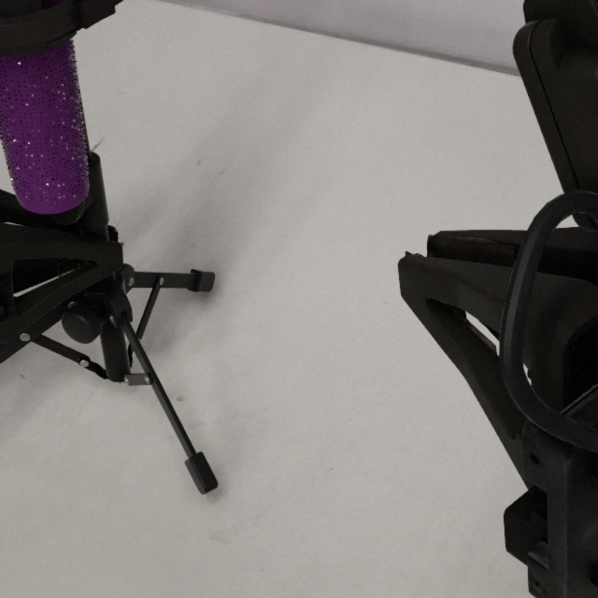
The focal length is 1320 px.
| the spot at pixel (255,479) camera range (cm) | 73 |
| camera range to the black microphone tripod stand near (96,301) (cm) | 72 |
| range to the spot at pixel (249,553) (cm) | 70 |
| which farther the spot at pixel (213,399) or the spot at pixel (562,352) | spot at pixel (213,399) |
| estimated depth of the spot at pixel (469,492) (cm) | 71 |
| distance between the black microphone tripod stand near (96,301) and the spot at pixel (562,352) (cm) | 44 |
